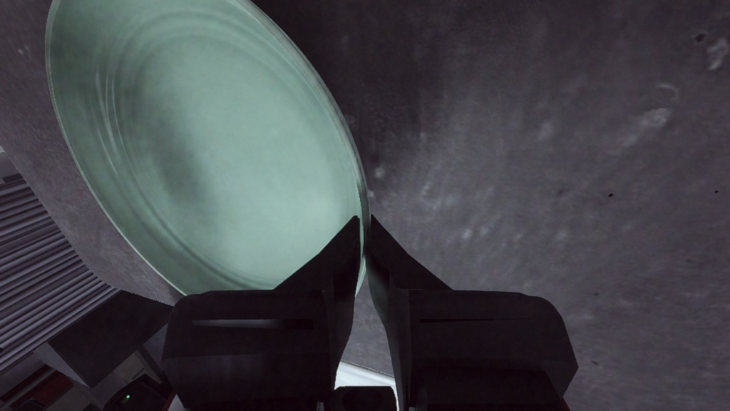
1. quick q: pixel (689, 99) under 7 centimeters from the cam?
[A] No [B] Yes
A
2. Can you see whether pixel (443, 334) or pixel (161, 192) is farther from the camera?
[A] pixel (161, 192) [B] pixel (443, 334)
A
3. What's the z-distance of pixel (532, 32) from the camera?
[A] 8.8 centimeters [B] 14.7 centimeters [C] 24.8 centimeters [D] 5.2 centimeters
B
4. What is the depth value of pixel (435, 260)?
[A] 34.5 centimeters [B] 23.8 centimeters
B
